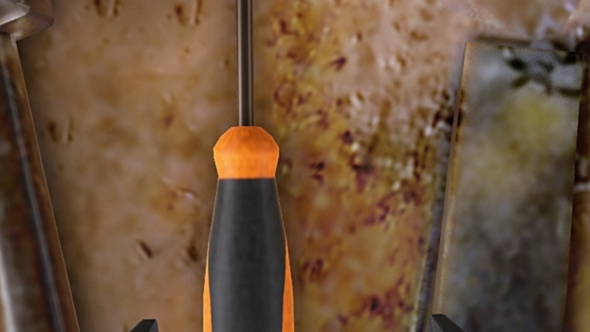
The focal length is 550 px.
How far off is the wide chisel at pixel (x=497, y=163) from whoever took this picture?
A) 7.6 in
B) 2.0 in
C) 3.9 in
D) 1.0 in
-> A) 7.6 in
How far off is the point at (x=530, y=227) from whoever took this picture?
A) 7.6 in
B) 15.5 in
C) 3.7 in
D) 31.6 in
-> A) 7.6 in
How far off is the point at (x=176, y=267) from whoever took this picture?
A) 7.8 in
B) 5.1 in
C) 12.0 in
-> A) 7.8 in
